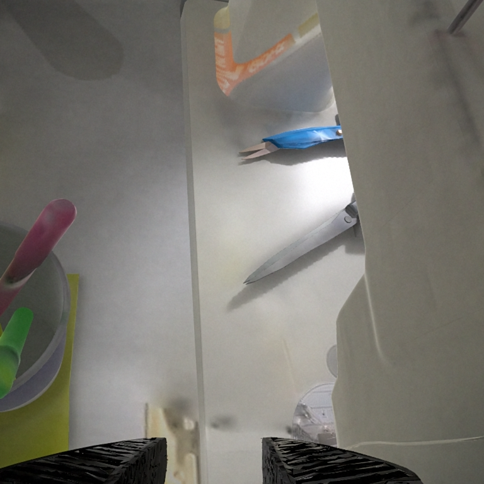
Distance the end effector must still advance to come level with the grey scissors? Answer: 204 mm
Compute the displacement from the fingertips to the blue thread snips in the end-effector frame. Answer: Right: 36 mm, up: 160 mm, forward: 252 mm
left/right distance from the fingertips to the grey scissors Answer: Right: 34 mm
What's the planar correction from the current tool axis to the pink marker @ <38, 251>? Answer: Left: 76 mm, up: 61 mm
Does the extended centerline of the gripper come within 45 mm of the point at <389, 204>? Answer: Nope
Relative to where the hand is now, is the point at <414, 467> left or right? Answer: Right
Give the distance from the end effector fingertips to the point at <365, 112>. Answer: 150 mm
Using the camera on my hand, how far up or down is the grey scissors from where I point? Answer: Up: 58 mm
